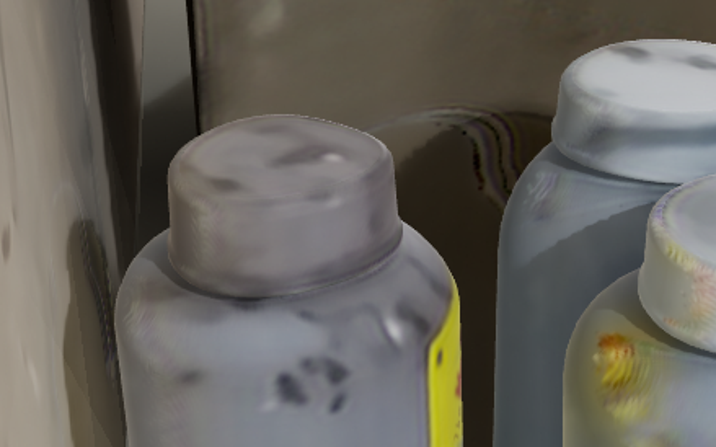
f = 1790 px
Work out how far the spot at pixel (35, 331) is from the camera's viewpoint.
Answer:
Approximately 400mm.
Give me the range from the camera to the spot at pixel (12, 22).
Answer:
I'd estimate 404mm.
Judging by depth only, is the spot at pixel (400, 177) nearer to the viewer than the spot at pixel (284, 224)? Write 1 for yes and 0 for no.
Answer:
0
If I'm looking through this camera, how far away is the spot at pixel (296, 433)?
Answer:
Looks like 396mm.
Range to the spot at pixel (543, 358)?
Answer:
Roughly 461mm.
Range to the spot at pixel (689, 15)?
Answer:
Roughly 558mm from the viewpoint.
